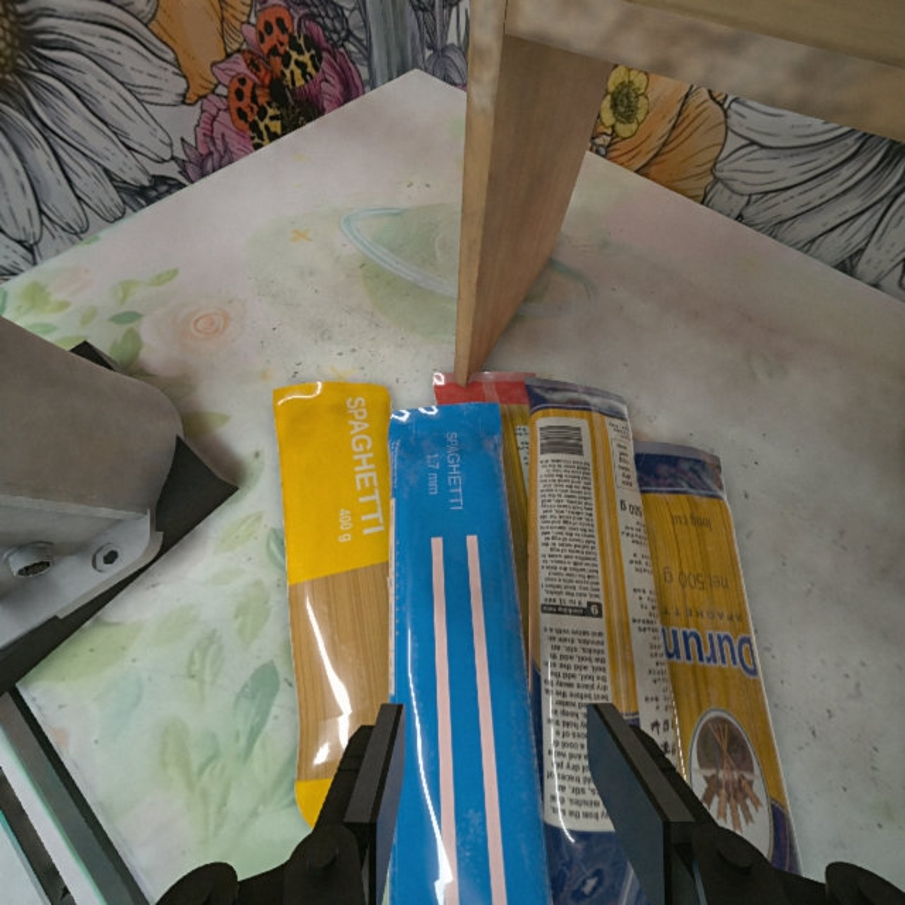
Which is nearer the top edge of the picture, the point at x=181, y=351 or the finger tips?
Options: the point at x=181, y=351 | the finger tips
the point at x=181, y=351
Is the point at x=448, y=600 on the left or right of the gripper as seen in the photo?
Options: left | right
left
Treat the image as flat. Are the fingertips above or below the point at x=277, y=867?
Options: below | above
above
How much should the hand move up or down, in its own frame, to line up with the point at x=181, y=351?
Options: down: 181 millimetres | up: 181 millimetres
up: 181 millimetres
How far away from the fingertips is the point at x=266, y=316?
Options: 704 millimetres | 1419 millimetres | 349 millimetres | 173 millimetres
349 millimetres
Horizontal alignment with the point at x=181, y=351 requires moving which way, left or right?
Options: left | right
left
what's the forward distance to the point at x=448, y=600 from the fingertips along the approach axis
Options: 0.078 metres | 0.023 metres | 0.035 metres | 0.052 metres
0.078 metres
